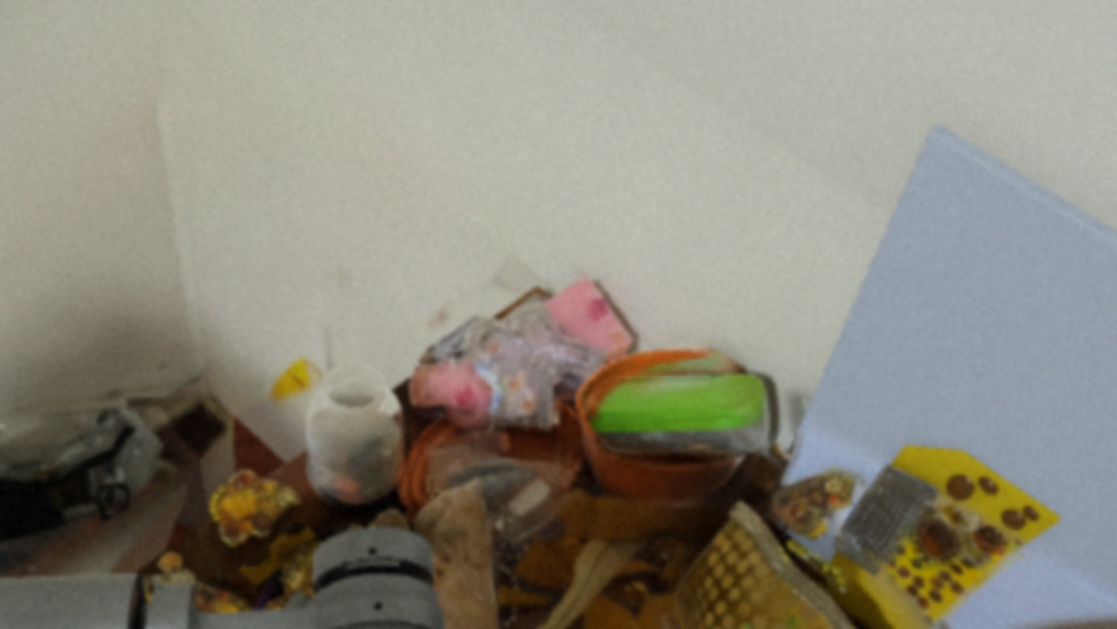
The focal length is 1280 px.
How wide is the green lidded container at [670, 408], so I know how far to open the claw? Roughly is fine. Looks like 6 cm.
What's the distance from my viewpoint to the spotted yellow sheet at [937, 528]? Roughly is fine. Around 95 cm.
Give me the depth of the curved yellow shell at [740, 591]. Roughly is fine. Around 92 cm.
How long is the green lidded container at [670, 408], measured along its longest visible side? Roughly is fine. Looks like 15 cm.
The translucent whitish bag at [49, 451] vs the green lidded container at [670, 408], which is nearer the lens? The green lidded container.
